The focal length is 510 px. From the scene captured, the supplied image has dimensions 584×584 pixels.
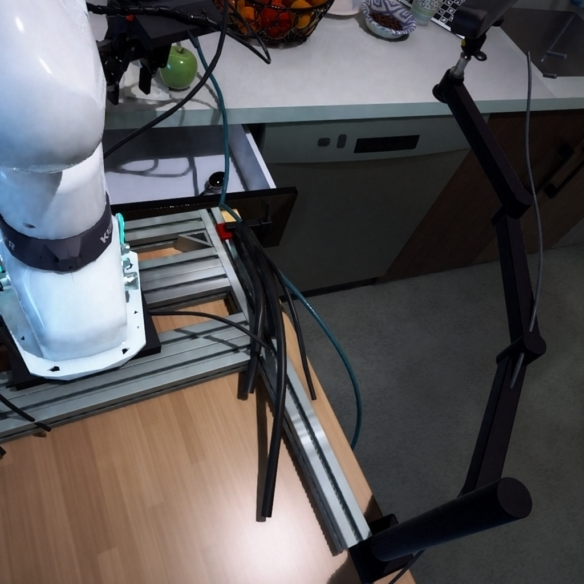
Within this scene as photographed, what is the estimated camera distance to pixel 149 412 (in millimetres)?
664

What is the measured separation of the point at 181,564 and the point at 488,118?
48.59 inches

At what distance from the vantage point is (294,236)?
1.438 meters

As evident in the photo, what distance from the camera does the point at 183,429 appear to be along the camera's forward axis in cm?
66.3

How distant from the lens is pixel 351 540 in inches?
23.74

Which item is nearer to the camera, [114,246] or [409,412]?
[114,246]

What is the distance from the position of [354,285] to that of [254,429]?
1313mm

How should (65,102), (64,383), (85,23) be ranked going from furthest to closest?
(64,383)
(85,23)
(65,102)

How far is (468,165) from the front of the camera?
1494 mm

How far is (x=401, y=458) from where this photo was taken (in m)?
1.613

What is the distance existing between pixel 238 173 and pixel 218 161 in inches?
2.09

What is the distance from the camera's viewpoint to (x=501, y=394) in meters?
0.521

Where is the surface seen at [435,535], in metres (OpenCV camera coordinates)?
(0.138, 0.234, 0.494)

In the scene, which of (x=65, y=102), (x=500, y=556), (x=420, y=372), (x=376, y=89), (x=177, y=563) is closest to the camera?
(x=65, y=102)

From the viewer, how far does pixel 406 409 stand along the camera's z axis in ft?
5.621

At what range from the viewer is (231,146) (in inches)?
46.05

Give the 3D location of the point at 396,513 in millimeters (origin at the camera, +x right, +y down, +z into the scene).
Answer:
(308, 653, 1513)

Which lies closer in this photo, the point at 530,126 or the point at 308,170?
the point at 308,170

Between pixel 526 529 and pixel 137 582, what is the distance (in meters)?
1.424

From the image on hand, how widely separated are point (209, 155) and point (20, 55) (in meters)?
0.826

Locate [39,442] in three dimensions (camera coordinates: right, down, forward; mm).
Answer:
(-301, 180, 612)

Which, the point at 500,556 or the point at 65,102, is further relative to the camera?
the point at 500,556

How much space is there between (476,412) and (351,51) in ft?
4.067
